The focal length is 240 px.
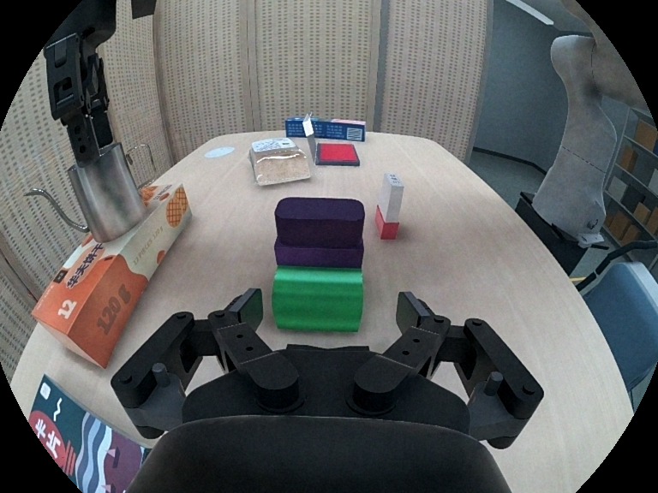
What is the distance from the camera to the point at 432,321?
0.098m

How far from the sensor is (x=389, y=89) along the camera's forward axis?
84.1 cm

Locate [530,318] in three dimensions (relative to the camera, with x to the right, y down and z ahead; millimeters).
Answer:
(201, 72, 172)

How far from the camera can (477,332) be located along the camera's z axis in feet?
0.277

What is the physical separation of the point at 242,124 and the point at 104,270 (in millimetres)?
1007

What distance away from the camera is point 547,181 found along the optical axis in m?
0.316

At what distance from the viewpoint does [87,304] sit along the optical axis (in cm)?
11.4

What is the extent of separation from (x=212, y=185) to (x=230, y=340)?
0.363 meters

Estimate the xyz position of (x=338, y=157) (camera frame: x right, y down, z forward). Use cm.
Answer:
(1.9, -17.2, 44.0)

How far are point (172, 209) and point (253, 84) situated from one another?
86.8 centimetres

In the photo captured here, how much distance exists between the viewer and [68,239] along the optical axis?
413mm

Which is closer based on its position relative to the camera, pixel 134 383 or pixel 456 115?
pixel 134 383

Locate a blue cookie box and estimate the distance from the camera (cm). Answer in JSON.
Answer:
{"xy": [342, 126], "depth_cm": 55.0}

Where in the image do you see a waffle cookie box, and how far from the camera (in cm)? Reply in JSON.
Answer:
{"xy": [102, 303], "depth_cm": 13.1}

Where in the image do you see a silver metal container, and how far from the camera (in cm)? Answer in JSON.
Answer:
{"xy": [114, 205], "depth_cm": 15.7}

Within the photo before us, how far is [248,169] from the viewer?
1.358ft

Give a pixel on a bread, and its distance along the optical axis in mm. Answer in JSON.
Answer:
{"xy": [269, 163], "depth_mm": 337}

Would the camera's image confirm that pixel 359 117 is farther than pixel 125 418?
Yes

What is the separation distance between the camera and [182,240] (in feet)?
0.832

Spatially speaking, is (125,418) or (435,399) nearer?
(435,399)

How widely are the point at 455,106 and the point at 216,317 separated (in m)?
1.191

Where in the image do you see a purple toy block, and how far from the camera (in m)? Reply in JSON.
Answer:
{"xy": [321, 228], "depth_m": 0.153}
